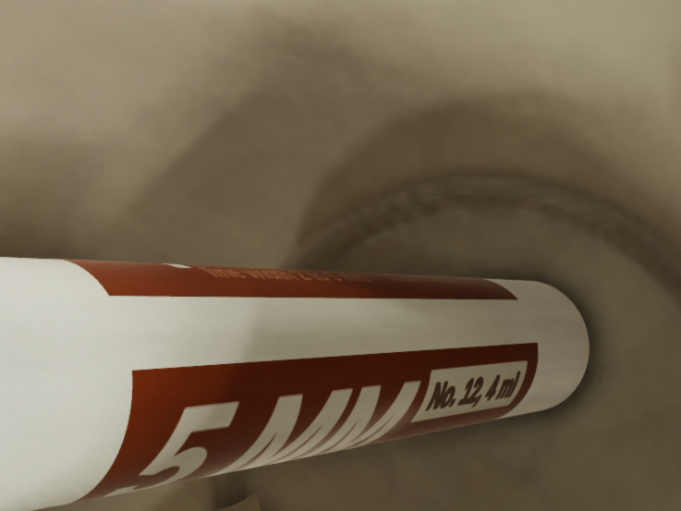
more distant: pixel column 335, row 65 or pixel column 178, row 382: pixel column 335, row 65
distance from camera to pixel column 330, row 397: 83 mm
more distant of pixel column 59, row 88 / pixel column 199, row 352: pixel column 59, row 88
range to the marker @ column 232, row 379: 72 mm
